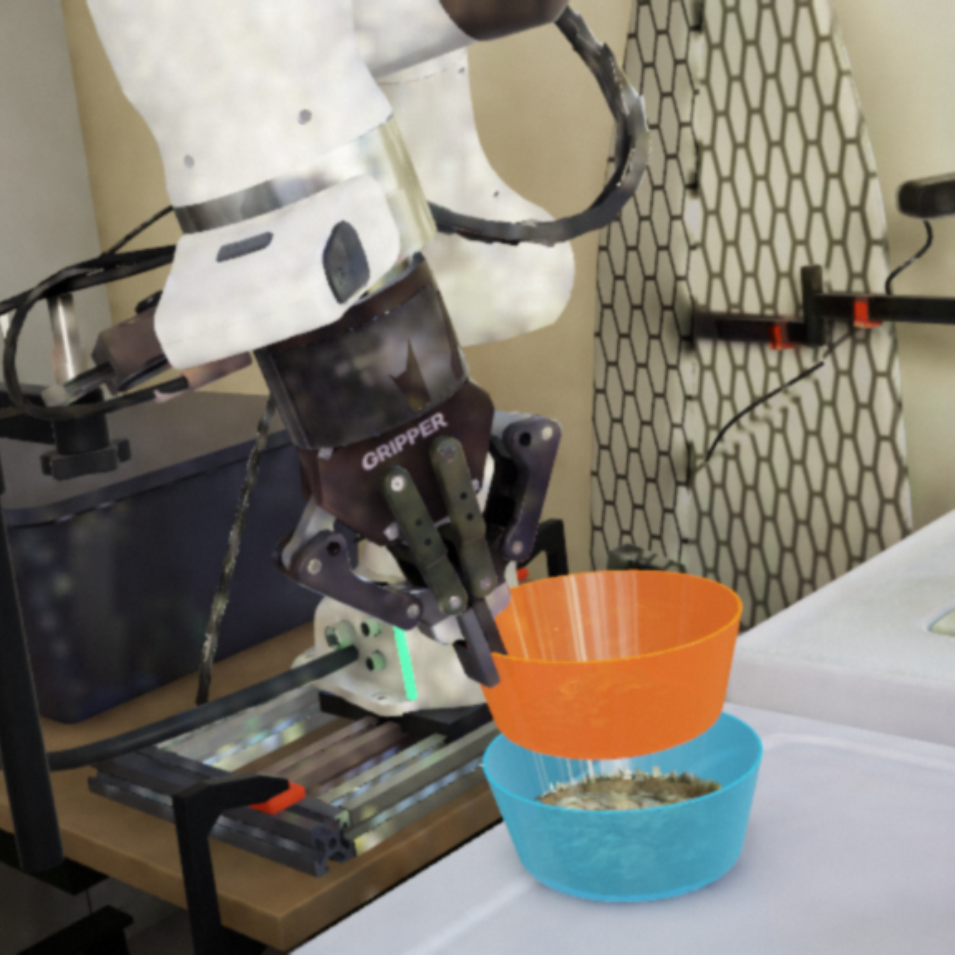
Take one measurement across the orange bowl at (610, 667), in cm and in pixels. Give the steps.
True size ≈ 9.6 cm
Edge pixels: (494, 664), (731, 664)
Size in the image = 731 - 494 = 237 px
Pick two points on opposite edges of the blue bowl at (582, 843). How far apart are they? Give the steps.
True size ≈ 10.1 cm
Edge pixels: (505, 823), (752, 799)
Size in the image = sqrt((752 - 505)^2 + (823 - 799)^2) = 248 px
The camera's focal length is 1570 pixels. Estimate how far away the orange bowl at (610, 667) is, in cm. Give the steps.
Distance = focal length * true size / size in the image = 1570 * 9.6 / 237 = 63.6 cm
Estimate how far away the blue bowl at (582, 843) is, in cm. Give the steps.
Distance = focal length * true size / size in the image = 1570 * 10.1 / 248 = 63.9 cm
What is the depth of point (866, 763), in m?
0.740
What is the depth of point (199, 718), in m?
1.255
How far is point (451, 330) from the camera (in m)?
0.589
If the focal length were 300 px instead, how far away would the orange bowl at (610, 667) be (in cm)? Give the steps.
Distance = focal length * true size / size in the image = 300 * 9.6 / 237 = 12.2 cm
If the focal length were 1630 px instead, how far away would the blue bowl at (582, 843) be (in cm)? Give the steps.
Distance = focal length * true size / size in the image = 1630 * 10.1 / 248 = 66.4 cm
